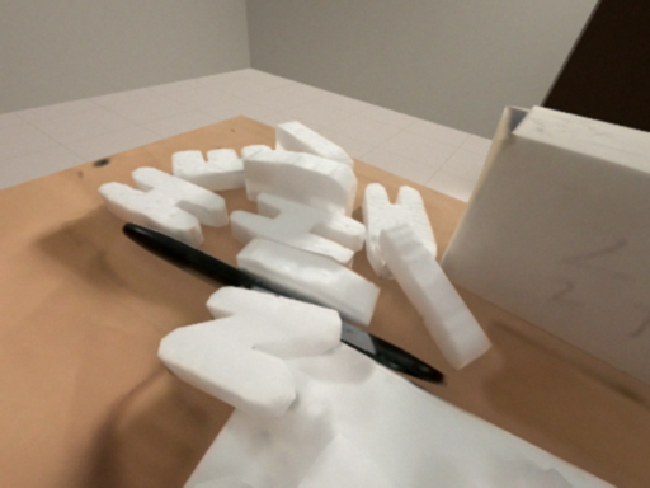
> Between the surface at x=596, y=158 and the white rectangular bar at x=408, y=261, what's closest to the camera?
Going with the surface at x=596, y=158.
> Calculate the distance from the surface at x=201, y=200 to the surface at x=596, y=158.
Roughly 162 mm.
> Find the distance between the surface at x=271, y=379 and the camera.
About 75 mm.
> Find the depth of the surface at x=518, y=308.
It's 127 mm away.
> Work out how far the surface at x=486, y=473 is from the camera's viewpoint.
Approximately 77 mm.
